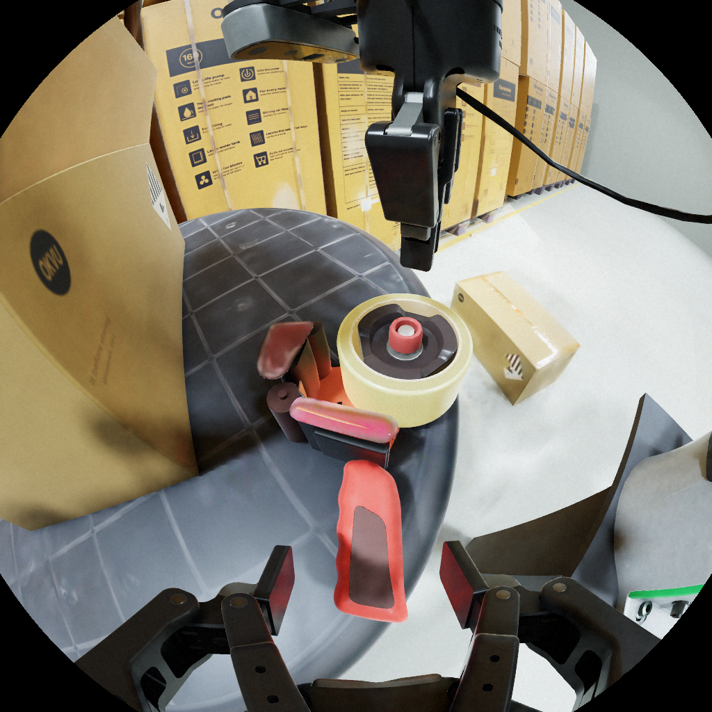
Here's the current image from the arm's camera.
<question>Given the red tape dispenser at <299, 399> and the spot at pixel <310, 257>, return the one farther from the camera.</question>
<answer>the spot at pixel <310, 257></answer>
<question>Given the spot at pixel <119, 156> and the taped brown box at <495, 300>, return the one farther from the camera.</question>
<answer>the taped brown box at <495, 300></answer>
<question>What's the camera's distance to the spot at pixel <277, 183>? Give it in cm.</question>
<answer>76.5 centimeters</answer>
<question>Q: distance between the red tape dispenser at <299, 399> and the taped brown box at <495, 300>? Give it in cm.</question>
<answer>105.1 centimeters</answer>
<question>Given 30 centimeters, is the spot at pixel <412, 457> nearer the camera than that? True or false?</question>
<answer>true</answer>
